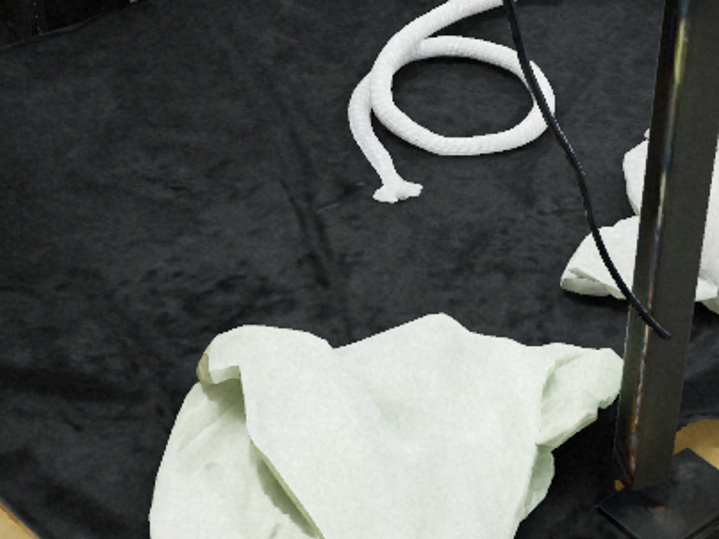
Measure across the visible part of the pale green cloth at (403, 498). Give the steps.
True span ~ 19.2 cm
Edge pixels: (149, 515), (547, 489)
Apparent span = sqrt((547 - 149)**2 + (515 - 489)**2) = 399 px
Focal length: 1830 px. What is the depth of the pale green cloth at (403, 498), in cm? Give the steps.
Depth = focal length * true span / apparent span = 1830 * 19.2 / 399 = 88.1 cm
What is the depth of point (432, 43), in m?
1.210
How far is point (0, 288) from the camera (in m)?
1.015
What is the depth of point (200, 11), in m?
1.244
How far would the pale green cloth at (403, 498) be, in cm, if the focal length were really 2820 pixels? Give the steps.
Depth = focal length * true span / apparent span = 2820 * 19.2 / 399 = 135.7 cm
